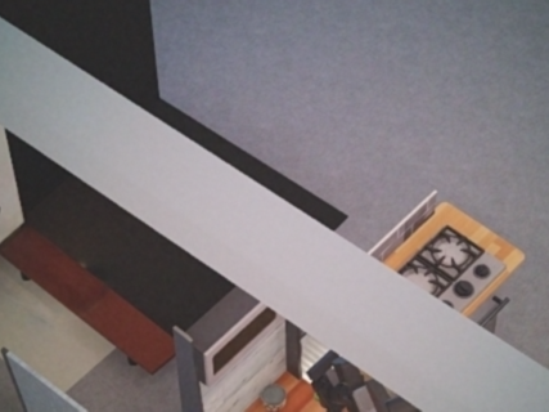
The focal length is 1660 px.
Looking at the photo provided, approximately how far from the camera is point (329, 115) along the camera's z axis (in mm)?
5544

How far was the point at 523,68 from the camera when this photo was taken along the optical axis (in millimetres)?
5662

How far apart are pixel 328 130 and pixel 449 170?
1.397 ft

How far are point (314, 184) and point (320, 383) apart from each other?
1.373 meters

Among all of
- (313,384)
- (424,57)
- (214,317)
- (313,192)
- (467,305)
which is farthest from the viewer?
(424,57)

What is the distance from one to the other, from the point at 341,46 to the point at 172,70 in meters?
0.586

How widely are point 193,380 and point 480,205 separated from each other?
1.704 metres

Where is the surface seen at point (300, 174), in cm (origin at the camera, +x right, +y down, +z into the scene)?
(8.3, -10.2, 538.9)

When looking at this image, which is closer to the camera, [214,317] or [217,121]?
[214,317]

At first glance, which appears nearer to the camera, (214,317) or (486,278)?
(214,317)

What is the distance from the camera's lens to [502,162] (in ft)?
17.743

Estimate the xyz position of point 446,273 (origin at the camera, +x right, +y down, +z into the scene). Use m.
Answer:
(0.463, 0.181, 4.466)

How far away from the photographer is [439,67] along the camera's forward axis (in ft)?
18.604

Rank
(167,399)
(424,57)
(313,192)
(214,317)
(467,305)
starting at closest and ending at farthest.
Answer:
(214,317)
(467,305)
(167,399)
(313,192)
(424,57)

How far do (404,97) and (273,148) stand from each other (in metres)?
0.493

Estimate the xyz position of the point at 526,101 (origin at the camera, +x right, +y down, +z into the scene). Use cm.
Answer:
(84.5, -35.1, 557.2)

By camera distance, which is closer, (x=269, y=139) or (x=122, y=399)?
(x=122, y=399)

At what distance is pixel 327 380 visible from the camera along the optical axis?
4.094m

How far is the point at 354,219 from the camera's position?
527.3 centimetres

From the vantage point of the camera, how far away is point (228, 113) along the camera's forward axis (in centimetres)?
555.3

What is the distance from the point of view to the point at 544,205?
529.8 cm

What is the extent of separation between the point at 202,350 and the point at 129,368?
1209 mm

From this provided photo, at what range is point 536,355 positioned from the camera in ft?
16.233
